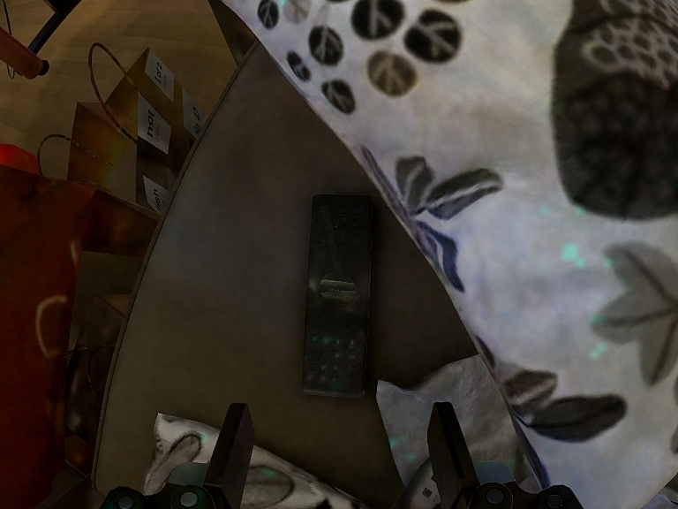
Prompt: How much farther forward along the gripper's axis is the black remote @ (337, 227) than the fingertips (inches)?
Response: 6.9

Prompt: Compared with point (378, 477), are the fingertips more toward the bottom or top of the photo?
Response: top

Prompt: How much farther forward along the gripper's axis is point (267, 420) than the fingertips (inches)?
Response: 4.5

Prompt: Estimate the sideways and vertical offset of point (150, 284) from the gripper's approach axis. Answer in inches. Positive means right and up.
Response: [-7.8, -1.6]

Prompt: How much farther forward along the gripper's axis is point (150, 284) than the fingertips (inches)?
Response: 7.5

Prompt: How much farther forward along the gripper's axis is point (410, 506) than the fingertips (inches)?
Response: 1.0

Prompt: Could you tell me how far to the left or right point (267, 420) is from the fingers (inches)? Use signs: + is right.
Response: -2.6

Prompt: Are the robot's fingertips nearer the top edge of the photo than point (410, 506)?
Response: yes

